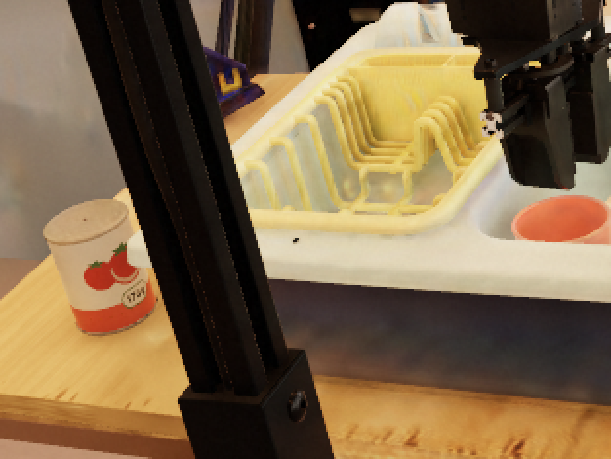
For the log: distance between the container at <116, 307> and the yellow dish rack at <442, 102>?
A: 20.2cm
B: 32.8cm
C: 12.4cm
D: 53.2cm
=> A
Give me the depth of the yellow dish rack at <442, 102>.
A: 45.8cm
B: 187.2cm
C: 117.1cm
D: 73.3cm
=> D
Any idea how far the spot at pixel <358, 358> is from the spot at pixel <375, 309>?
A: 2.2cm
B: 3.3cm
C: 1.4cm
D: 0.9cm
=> B
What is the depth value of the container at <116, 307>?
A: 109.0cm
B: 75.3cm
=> B
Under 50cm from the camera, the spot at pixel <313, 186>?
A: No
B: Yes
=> A
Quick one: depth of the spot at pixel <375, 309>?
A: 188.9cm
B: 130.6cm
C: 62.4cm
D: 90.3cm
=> C
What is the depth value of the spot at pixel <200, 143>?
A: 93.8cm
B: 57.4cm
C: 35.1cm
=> C
